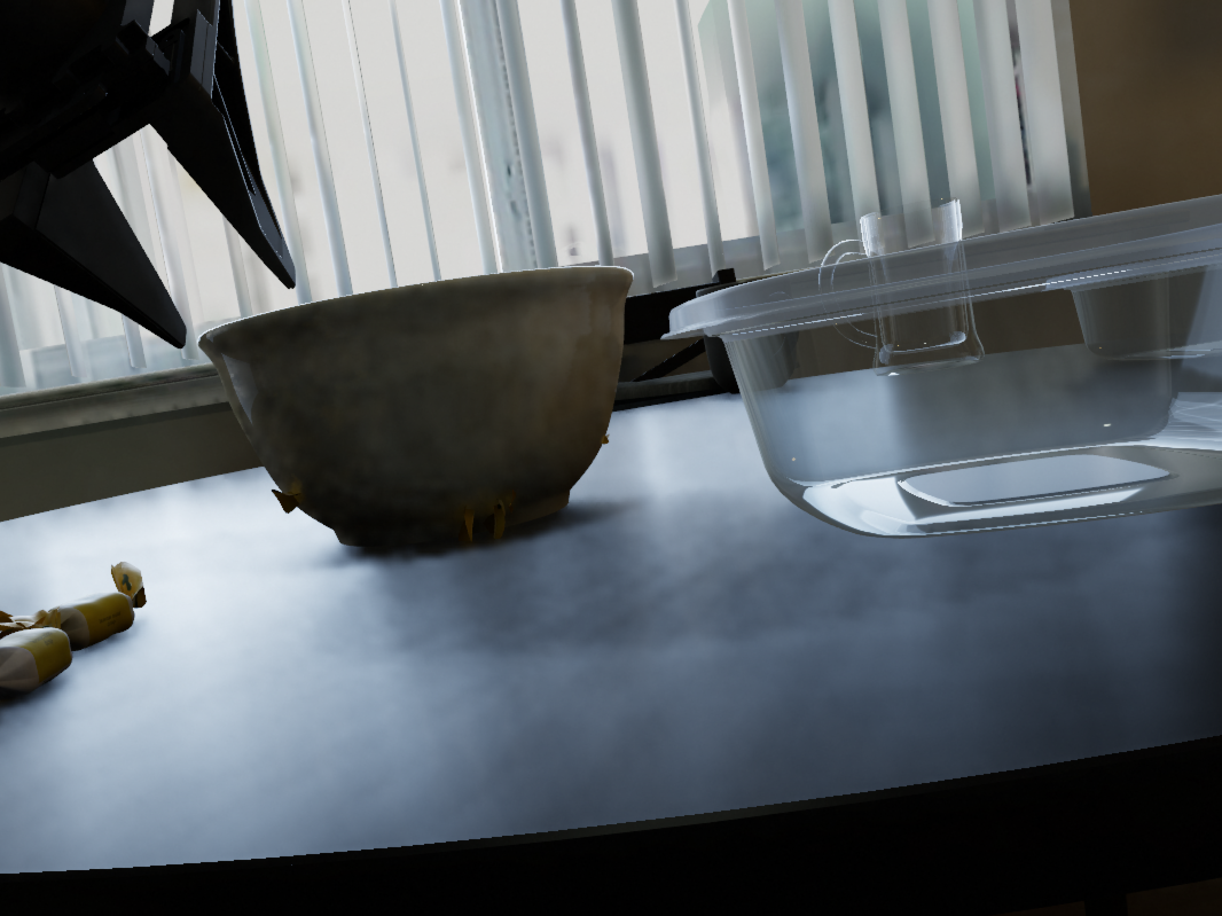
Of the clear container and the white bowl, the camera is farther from the white bowl.
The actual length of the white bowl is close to 13cm.
